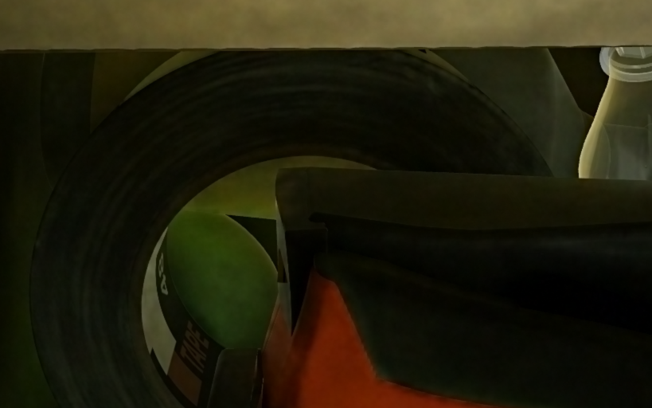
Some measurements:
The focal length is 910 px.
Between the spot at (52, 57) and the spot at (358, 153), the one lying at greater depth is the spot at (52, 57).
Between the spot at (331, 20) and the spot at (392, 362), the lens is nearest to the spot at (331, 20).
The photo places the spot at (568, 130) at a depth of 26.2 cm.
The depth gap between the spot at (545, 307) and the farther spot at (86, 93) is 10.7 cm.
